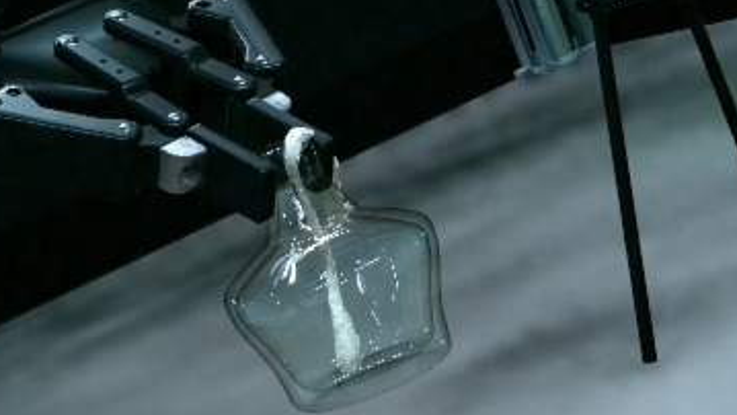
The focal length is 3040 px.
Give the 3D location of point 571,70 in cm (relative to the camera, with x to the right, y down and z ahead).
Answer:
(13.1, -8.8, 196.2)

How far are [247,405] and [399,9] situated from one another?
2.424 ft

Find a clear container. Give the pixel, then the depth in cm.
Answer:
(341, 296), 103.3 cm

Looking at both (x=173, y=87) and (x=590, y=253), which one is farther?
(x=590, y=253)

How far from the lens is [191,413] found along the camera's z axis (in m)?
1.311

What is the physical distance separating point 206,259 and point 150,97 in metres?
0.676

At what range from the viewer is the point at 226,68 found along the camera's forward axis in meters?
1.098

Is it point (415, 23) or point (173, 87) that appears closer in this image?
point (173, 87)

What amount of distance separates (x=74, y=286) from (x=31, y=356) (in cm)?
19.9

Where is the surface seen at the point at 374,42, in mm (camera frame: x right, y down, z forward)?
(4, -107, 1973)

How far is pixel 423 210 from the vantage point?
1.623m

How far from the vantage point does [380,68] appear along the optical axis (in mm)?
1973

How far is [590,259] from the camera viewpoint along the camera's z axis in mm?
1311

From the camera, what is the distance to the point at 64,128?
3.468ft

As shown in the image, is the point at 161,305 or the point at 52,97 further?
the point at 161,305

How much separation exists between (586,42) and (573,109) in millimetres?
240

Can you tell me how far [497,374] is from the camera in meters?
1.156

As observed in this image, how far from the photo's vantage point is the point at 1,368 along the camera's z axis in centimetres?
164.1
